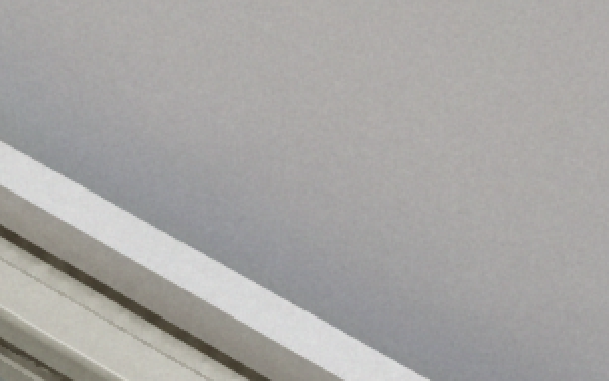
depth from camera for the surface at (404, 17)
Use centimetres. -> 20.6 cm.
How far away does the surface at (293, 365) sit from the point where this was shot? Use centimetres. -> 27.6 cm.
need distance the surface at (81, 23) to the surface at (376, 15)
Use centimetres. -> 6.4 cm.
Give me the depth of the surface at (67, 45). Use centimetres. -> 26.0 cm.
